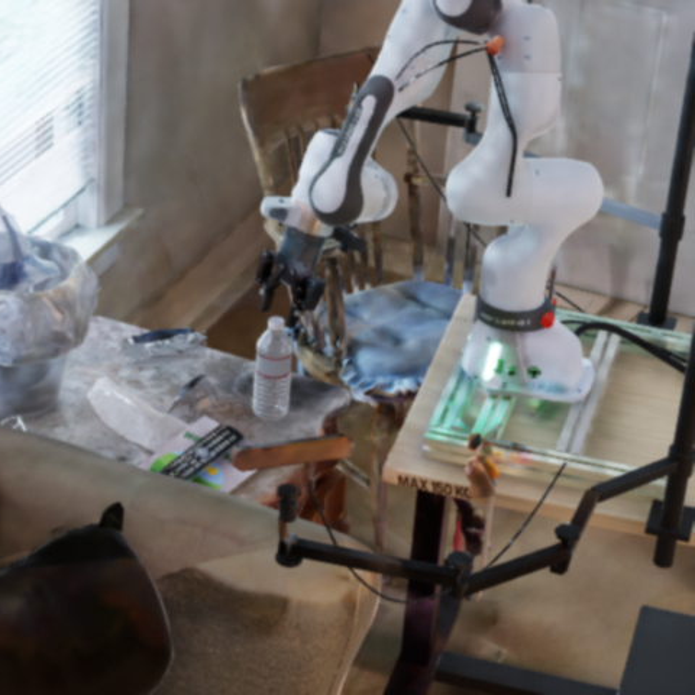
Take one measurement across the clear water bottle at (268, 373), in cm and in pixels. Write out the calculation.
Real span ≈ 6.3 cm
Edge pixels: (255, 373), (290, 375)
Apparent span = √((290 − 255)² + (375 − 373)²) = 35 px
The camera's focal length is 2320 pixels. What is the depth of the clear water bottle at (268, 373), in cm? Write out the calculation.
Distance from the camera = focal length × real span / apparent span = 2320 × 6.3 / 35 = 417.6 cm
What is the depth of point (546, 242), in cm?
377.1
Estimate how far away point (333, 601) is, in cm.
352.9
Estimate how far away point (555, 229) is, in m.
3.759
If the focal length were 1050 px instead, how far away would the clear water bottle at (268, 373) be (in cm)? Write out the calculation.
Distance from the camera = focal length × real span / apparent span = 1050 × 6.3 / 35 = 189.0 cm
